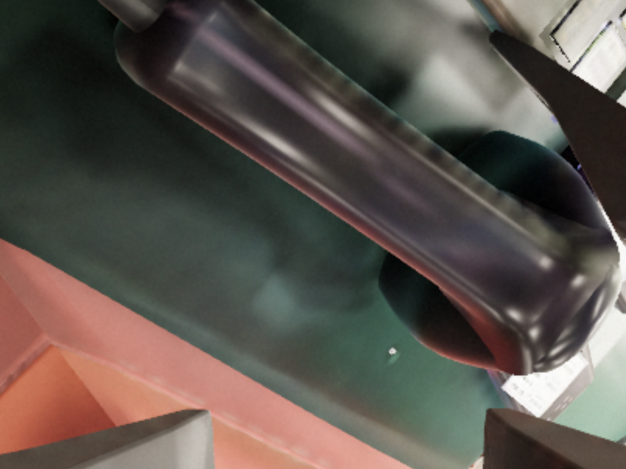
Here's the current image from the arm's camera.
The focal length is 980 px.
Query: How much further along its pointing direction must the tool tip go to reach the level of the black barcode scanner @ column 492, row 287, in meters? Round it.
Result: Around 0.13 m forward.
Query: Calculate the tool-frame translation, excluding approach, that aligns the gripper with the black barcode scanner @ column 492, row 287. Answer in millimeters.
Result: To center the black barcode scanner @ column 492, row 287 on the tool axis, the gripper moves 29 mm to the right and 25 mm down.
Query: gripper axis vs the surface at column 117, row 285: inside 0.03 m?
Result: Nope.
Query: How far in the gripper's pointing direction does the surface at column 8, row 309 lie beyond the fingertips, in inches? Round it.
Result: The surface at column 8, row 309 is 3 in ahead.
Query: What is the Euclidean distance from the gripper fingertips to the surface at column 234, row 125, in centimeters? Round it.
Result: About 9 cm from the surface at column 234, row 125.
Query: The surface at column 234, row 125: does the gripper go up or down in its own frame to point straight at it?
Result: In the tool frame, pointing straight at the surface at column 234, row 125 requires the gripper to move up.
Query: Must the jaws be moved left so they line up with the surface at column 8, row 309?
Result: Yep.
